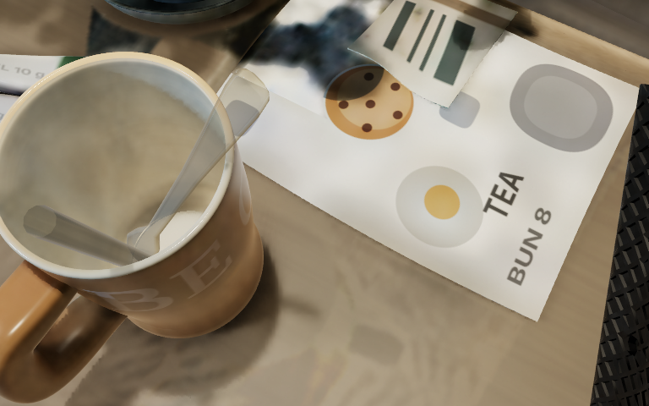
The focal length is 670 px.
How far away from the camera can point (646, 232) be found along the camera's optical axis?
0.07 m

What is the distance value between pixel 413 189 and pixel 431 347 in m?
0.09

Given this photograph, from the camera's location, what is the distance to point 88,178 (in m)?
0.31

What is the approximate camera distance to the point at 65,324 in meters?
0.28

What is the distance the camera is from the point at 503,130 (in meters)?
0.38

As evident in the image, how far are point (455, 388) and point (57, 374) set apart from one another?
18.3 cm

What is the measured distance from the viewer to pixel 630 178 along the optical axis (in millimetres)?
76

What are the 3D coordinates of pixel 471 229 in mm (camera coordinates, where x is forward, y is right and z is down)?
(357, 79, 14)

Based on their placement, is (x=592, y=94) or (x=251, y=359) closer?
(x=251, y=359)

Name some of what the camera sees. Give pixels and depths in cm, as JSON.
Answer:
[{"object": "printed paper leaflet", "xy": [520, 109], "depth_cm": 38.5}, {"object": "striped white packet", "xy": [406, 45], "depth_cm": 40.3}, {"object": "clear plastic spoon", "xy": [222, 121], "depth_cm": 21.9}]

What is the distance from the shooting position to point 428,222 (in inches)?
14.16

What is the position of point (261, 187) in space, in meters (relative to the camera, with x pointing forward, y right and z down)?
(0.373, -0.035, -0.009)

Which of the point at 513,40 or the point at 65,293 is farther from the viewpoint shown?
the point at 513,40

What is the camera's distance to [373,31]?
408mm

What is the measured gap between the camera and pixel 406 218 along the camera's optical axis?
1.184ft

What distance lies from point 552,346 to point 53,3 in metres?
0.36

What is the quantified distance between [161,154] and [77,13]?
0.16 m

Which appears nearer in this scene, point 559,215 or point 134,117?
point 134,117
